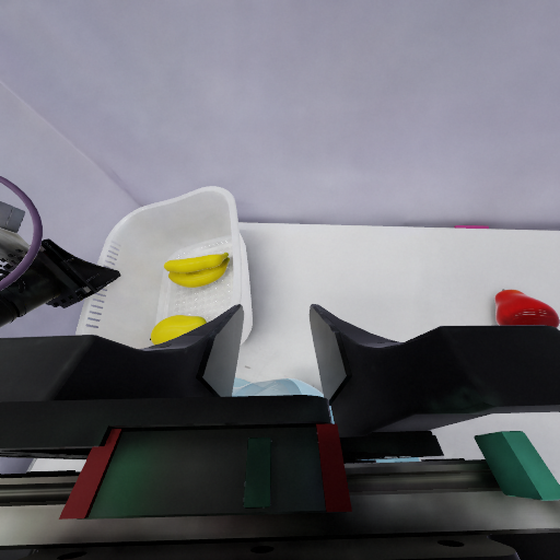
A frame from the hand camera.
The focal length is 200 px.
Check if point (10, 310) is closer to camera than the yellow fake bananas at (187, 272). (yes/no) Yes
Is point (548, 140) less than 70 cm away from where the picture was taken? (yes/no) Yes
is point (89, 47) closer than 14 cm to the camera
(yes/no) No
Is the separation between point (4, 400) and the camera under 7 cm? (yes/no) Yes
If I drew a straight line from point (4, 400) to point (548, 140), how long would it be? Approx. 50.8 cm
